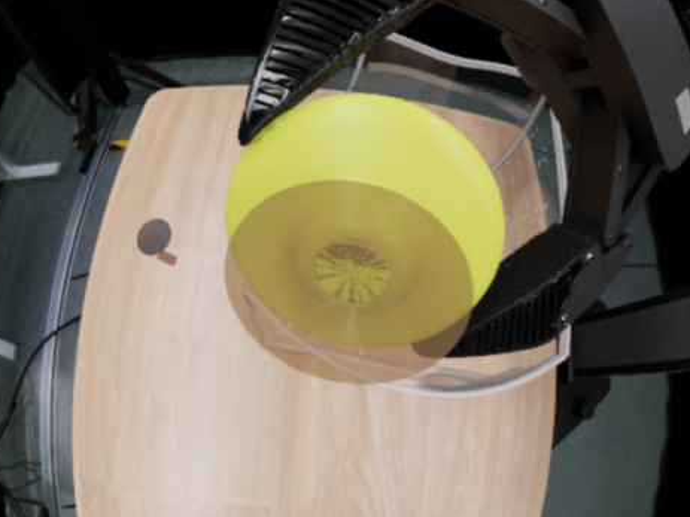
Prompt: How far into the scene is the spot at pixel 204,477, counting from the camera? I need it in inches. Roughly is fine. Just the number.
Response: 11

Prompt: The yellow-green cat toy at 380,239 closer than the spot at pixel 248,505? (Y/N)
Response: Y.

Prompt: Which one is more in the foreground, the spot at pixel 136,383 or the spot at pixel 81,125?
Response: spot at pixel 136,383

Prompt: What's the straight distance from the yellow-green cat toy at 380,239 over to the spot at pixel 81,125? I need it in inches. Roughly is fine. Just the number.
Response: 70

Prompt: Need depth of the spot at pixel 277,484 from the camera. I need it in inches. Roughly is fine. Just the number.
Response: 12

Prompt: What's the distance to the spot at pixel 298,87 from the camera position? I need it in inches. Roughly is fine. Just the number.
Response: 3

